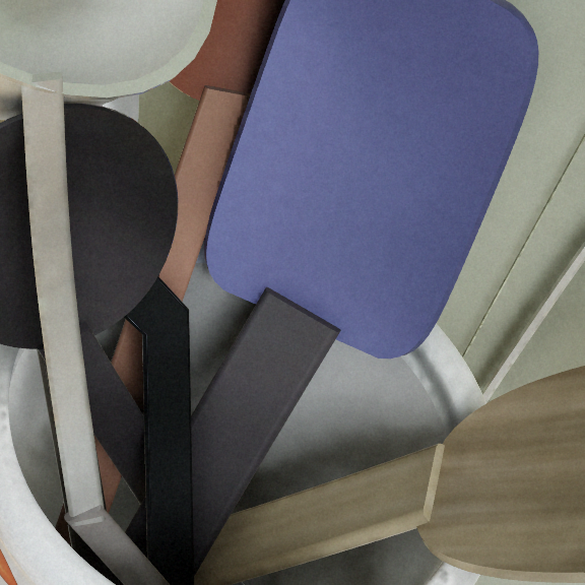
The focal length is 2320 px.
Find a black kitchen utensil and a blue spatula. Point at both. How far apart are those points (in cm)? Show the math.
Black kitchen utensil: pixel (175, 557), depth ≈ 65.7 cm
Blue spatula: pixel (403, 135), depth ≈ 60.2 cm
Offset across the image ≈ 12.9 cm
Depth offset = 65.7 − 60.2 = 5.5 cm
Straight-line distance = √(offset across the image² + depth offset²) = √(12.9² + 5.5²) = 14.0 cm
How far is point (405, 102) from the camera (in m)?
0.60
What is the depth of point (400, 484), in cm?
61.4
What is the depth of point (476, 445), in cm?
60.0
